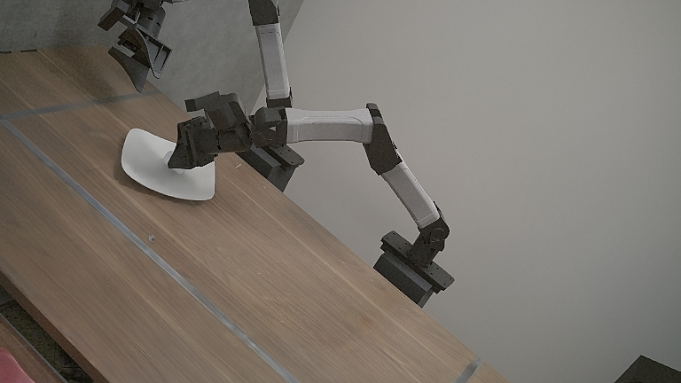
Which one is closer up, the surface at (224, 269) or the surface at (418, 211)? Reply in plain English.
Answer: the surface at (224, 269)
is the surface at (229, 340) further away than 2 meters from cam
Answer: No
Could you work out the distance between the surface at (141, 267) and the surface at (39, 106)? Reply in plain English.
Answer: The distance is about 0.51 meters.
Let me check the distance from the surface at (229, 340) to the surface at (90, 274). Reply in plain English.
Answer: approx 0.27 meters
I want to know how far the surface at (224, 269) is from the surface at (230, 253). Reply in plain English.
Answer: Looks like 0.06 meters.
